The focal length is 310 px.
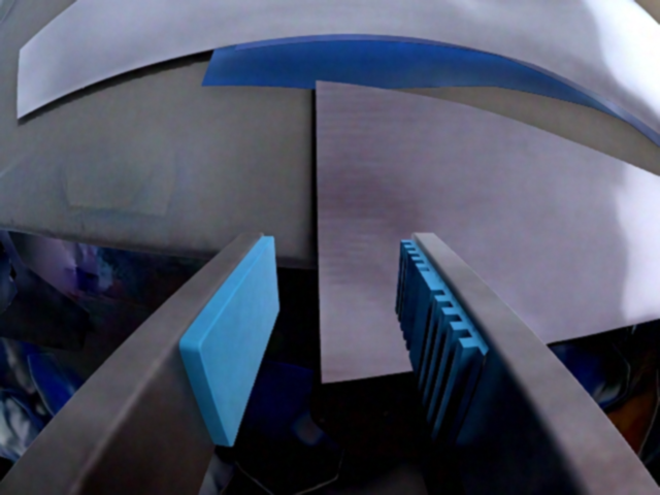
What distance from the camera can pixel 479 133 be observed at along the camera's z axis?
4.32 inches

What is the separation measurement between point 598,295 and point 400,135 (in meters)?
0.132

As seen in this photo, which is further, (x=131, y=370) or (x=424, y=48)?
(x=424, y=48)

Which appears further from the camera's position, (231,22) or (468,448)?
(231,22)

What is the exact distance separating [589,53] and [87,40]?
0.880 ft

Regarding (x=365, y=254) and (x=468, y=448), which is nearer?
(x=468, y=448)

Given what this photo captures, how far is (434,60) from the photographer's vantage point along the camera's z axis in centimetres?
10.6

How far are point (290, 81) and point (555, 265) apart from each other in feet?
0.458

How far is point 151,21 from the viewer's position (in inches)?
4.07

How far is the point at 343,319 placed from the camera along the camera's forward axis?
0.396ft

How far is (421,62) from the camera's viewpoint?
0.107m

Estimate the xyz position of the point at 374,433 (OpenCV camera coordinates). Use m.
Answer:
(0.103, 0.427, 0.620)

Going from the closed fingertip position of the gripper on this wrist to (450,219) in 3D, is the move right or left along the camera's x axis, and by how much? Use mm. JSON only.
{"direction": "right", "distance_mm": 45}

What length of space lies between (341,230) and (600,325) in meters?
0.151

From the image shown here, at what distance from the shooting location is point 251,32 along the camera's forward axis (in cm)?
10.5

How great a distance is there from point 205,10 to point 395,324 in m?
0.161

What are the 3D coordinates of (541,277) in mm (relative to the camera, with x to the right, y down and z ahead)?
(96, 14, 117)

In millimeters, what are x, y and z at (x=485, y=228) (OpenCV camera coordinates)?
(63, -8, 115)

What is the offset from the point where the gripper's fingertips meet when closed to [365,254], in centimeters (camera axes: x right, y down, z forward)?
(1.2, -0.5, 3.7)

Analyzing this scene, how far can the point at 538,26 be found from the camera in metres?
0.100

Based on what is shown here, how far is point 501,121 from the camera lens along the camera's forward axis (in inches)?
4.28

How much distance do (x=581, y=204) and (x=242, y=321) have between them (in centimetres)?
15.1

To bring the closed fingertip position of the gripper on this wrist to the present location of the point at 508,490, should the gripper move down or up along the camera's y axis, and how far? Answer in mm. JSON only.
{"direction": "down", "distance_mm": 19}

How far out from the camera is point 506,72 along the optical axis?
0.106m

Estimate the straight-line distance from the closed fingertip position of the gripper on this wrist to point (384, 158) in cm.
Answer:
5.5
